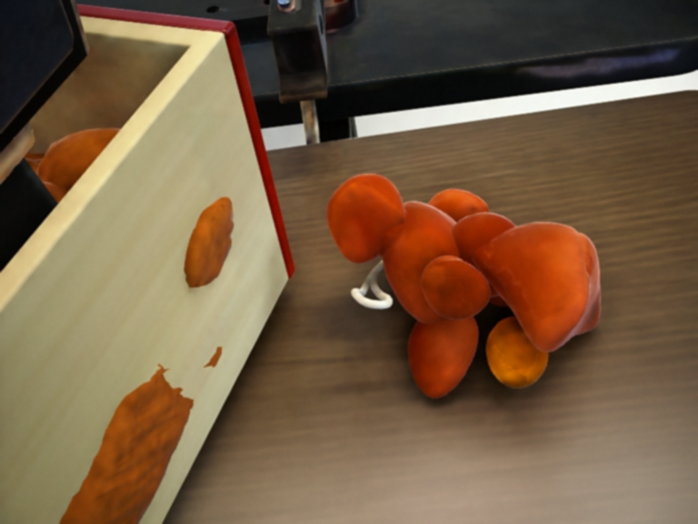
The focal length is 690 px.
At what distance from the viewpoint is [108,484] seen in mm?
140

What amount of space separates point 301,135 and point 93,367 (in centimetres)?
131.9

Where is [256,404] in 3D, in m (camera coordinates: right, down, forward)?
(-0.026, 0.041, 0.199)

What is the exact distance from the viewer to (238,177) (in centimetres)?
16.9

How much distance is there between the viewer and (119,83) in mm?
164

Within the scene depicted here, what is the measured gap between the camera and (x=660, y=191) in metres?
0.24

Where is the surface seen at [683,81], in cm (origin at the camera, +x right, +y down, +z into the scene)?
(67.8, -36.6, 140.6)

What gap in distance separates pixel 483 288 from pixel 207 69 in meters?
0.08

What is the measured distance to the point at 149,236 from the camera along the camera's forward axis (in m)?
0.14

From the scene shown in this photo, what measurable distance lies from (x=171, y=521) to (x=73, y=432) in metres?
0.06

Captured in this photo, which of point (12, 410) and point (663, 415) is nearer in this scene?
point (12, 410)

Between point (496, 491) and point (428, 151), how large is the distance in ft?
0.43

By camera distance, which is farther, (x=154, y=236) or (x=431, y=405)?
(x=431, y=405)

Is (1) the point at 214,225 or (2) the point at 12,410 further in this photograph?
(1) the point at 214,225

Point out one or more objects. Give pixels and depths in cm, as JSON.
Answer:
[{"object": "orange plush toy", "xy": [456, 274], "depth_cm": 17.2}]

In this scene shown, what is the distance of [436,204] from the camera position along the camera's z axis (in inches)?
8.69

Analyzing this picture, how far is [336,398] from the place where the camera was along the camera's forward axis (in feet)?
0.65

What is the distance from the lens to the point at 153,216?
13.8 centimetres
